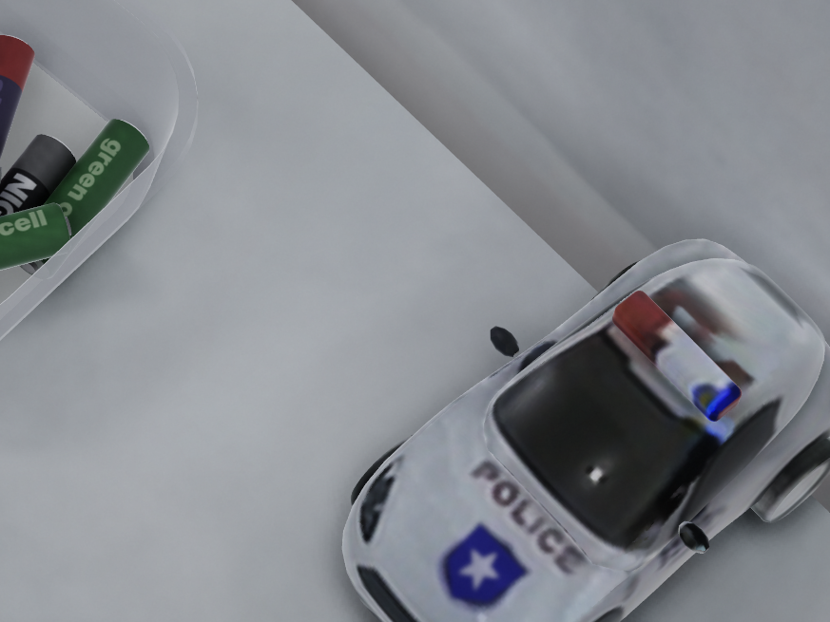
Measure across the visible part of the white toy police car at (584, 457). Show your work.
True span: about 6.9 cm
Opposite edges: (510, 361), (673, 572)
Span in pixels = sqrt((673 - 510)^2 + (572 - 361)^2) = 267 px
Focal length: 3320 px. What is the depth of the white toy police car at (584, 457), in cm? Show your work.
Depth = focal length * true span / span in pixels = 3320 * 6.9 / 267 = 85.8 cm
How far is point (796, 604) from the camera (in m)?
0.879
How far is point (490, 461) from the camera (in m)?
0.844
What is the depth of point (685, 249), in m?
0.882
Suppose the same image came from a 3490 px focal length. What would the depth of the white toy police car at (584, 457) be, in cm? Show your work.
Depth = focal length * true span / span in pixels = 3490 * 6.9 / 267 = 90.2 cm
